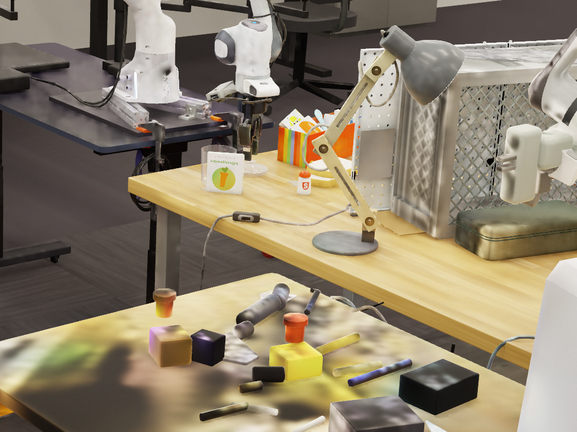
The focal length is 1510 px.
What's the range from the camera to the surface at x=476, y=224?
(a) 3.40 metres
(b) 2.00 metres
(a) 3.40 metres
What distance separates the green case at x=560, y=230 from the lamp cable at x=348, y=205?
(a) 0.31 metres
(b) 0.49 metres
(b) 0.49 metres
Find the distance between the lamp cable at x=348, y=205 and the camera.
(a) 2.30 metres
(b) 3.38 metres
(b) 3.38 metres
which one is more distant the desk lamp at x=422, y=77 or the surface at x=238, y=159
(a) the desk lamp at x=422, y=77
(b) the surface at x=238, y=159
(b) the surface at x=238, y=159
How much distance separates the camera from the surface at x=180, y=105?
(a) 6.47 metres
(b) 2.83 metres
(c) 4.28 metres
(c) 4.28 metres
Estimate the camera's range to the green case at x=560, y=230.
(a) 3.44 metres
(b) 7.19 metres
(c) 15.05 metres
(a) 3.44 metres
